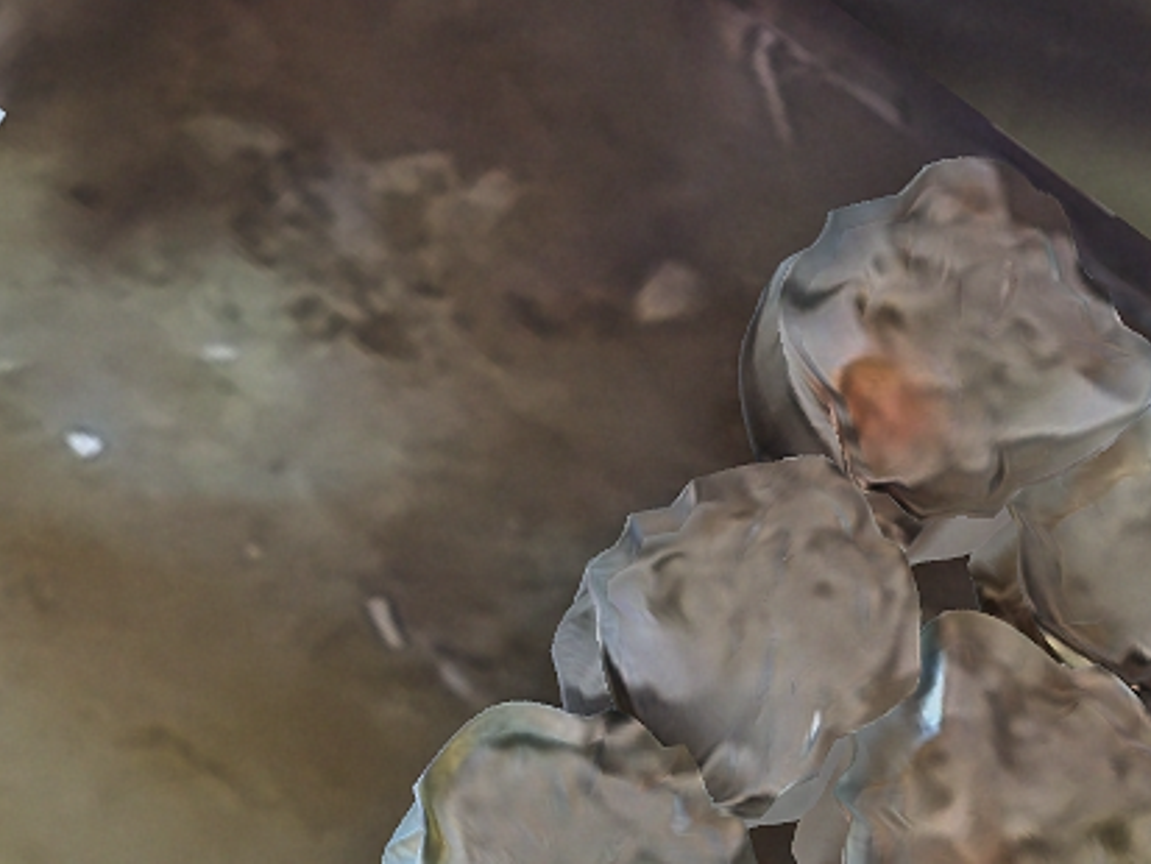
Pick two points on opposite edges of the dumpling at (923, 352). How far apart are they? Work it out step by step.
Physical size ≈ 3.4 cm
Edge pixels: (825, 226), (1029, 487)
Size in the image = √((1029 − 825)² + (487 − 226)²) = 331 px
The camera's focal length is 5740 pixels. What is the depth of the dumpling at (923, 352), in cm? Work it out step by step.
Depth = focal length × physical size / size in the image = 5740 × 3.4 / 331 = 59.0 cm
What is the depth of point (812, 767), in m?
0.558
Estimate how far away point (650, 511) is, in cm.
57.0
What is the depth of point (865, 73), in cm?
61.6
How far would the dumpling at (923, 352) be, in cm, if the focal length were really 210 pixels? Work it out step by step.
Depth = focal length × physical size / size in the image = 210 × 3.4 / 331 = 2.2 cm
